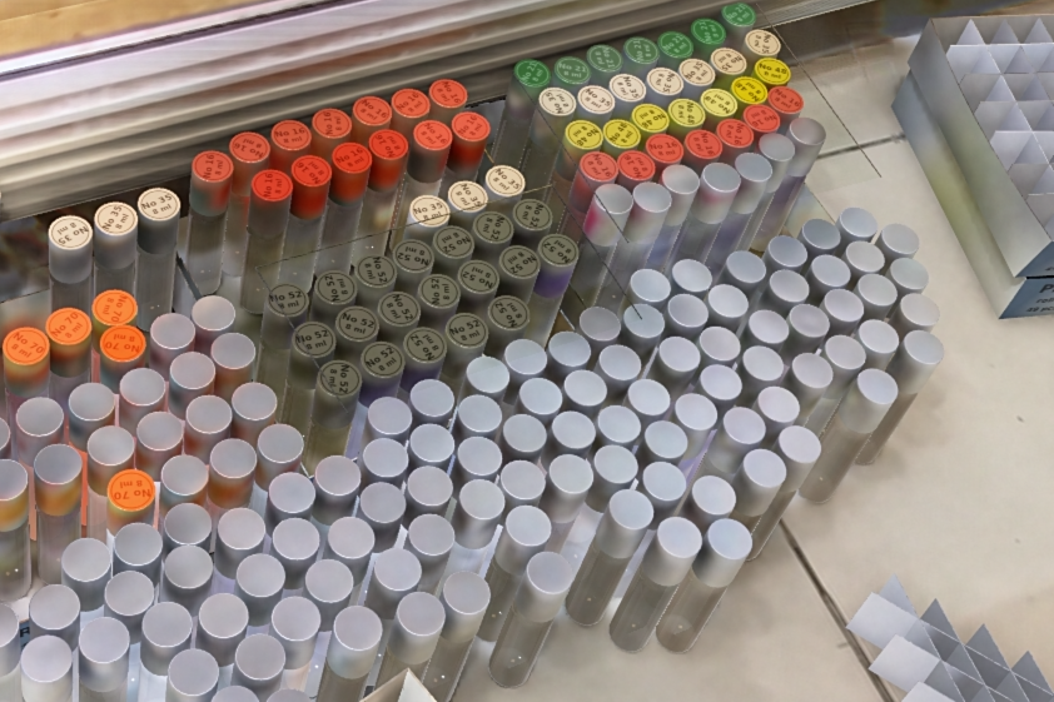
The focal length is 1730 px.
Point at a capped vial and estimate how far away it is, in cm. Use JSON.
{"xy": [348, 685], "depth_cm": 63.2}
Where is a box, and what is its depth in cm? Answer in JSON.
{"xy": [943, 100], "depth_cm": 88.8}
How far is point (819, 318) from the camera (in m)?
0.74
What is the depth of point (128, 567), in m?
0.62
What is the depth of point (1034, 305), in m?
0.86
